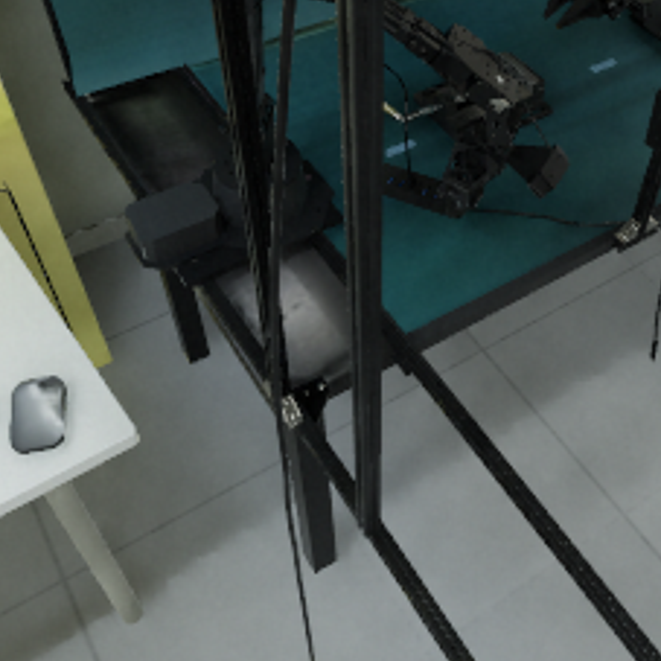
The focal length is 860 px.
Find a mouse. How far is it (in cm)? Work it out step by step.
Pixel: (30, 409)
Opposite edges: (37, 378), (37, 451)
Apparent size = 451 - 378 = 73 px
True size ≈ 9.0 cm
Distance from the camera = focal length · true size / apparent size = 860 · 9.0 / 73 = 106.0 cm
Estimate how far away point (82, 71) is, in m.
1.431
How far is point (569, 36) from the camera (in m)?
1.674
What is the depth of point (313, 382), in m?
1.114
